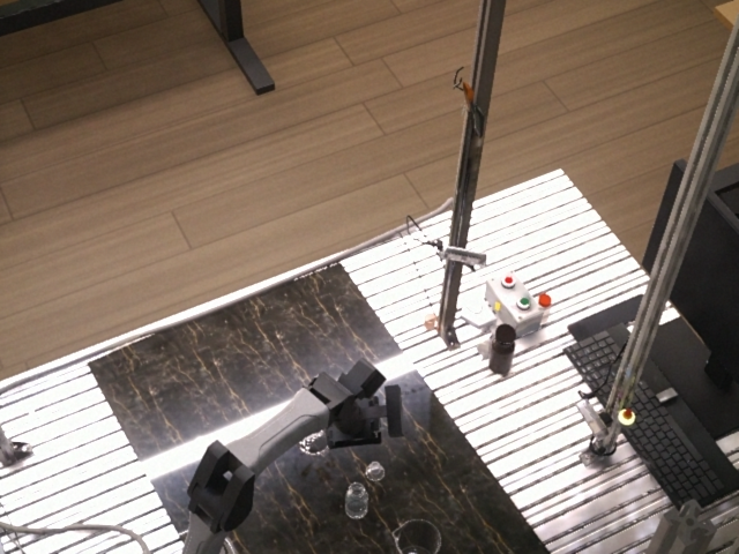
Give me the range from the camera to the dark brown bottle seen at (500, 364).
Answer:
2.48m.
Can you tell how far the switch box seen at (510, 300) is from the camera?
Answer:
2.56m.
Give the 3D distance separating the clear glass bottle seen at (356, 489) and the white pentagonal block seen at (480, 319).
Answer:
0.52m.
